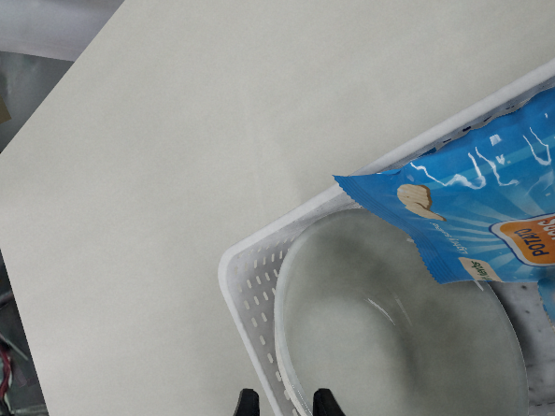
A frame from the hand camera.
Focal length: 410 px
left or right of the jaws: the surface at column 358, row 279
Right
Report the horizontal and vertical correction that brings the gripper in line with the surface at column 270, row 190. Measure in mm.
Left: 0 millimeters, then up: 40 millimeters
Give the horizontal offset in the image from the fingertips to the surface at column 178, row 385. Measure in mm.
Left: 82 millimeters
What is the projected distance from the fingertips to the surface at column 358, row 279 along the approach direction in mm?
109 millimeters
How far ahead of the fingertips, along the gripper's axis, is the surface at column 178, row 385 in mm?
213 millimeters
